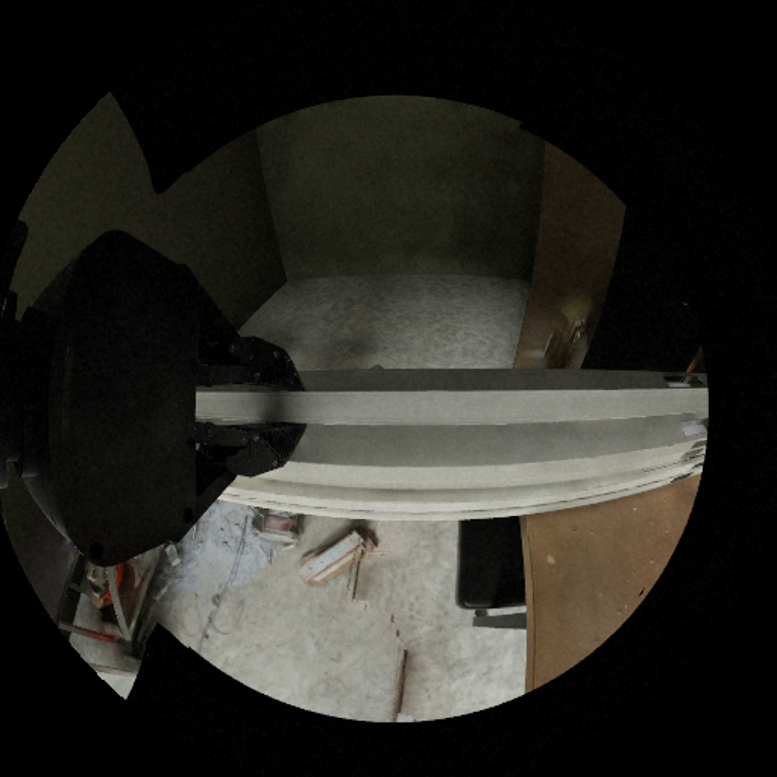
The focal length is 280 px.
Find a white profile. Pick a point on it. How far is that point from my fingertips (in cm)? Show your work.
Where the fingertips would meet: at (289, 407), depth ≈ 19.7 cm
White profile: at (551, 407), depth ≈ 15.2 cm
Ahead = object depth - fingertip depth = 15.2 - 19.7 = -4.5 cm
Right of the fingertips ≈ 17.2 cm
Down from the fingertips ≈ -0.3 cm
Total distance = √(ahead² + right² + down²) = √((-4.5)² + 17.2² + (-0.3)²) = 17.8 cm
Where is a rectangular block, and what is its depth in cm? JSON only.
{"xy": [331, 563], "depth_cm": 94.6}
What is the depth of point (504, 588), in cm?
71.7
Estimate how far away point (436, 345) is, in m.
2.088
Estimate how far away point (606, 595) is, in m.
0.153
